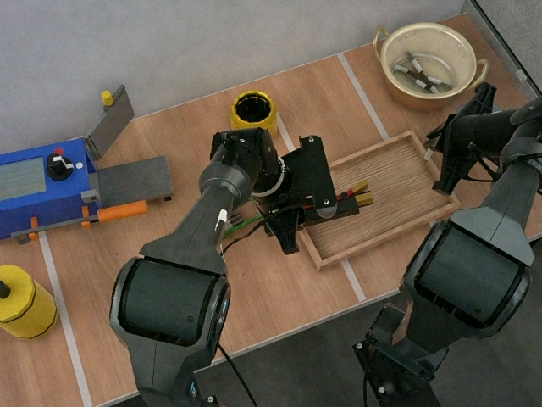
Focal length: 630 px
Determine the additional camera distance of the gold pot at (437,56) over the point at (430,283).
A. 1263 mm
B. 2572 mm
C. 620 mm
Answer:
C. 620 mm
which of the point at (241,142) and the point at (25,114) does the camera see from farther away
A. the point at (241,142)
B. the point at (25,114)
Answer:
B. the point at (25,114)
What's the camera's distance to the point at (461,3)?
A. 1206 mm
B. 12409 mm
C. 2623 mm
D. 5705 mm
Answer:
A. 1206 mm
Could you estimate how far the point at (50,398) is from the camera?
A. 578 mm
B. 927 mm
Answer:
B. 927 mm
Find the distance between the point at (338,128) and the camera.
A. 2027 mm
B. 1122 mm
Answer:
B. 1122 mm
